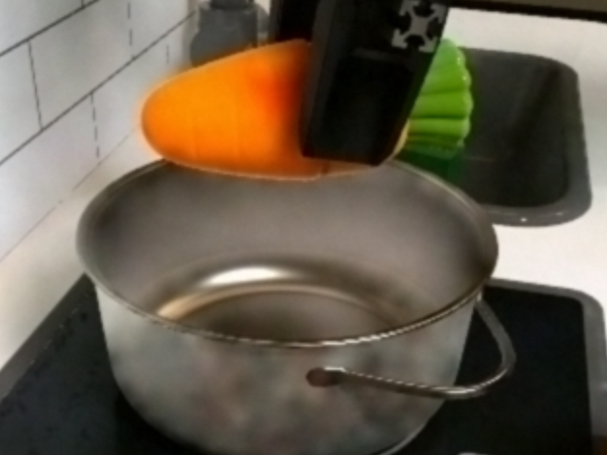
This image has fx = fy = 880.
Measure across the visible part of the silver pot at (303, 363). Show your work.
Real size ≈ 10.7 cm
Edge pixels: (100, 313), (494, 313)
Size in pixels = 494 − 100 = 394 px
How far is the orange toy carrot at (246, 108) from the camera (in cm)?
22.9
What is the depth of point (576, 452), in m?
0.26
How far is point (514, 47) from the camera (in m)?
0.60
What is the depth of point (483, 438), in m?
0.26
